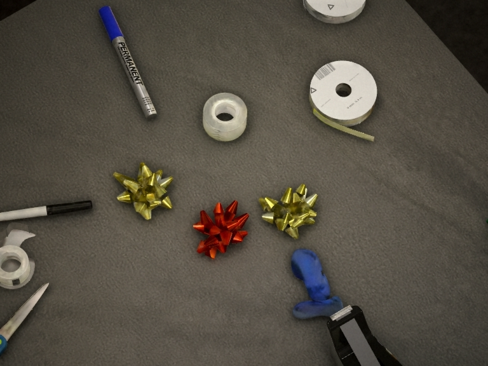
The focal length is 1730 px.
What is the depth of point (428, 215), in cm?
206.9
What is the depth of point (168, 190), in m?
2.078
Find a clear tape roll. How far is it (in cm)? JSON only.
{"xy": [236, 126], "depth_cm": 208.8}
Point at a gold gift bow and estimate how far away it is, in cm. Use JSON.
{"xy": [283, 220], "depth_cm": 204.5}
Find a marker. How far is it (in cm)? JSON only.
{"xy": [124, 57], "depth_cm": 213.9}
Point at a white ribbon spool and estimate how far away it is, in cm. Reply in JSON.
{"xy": [333, 79], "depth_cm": 212.7}
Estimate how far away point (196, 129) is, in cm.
211.5
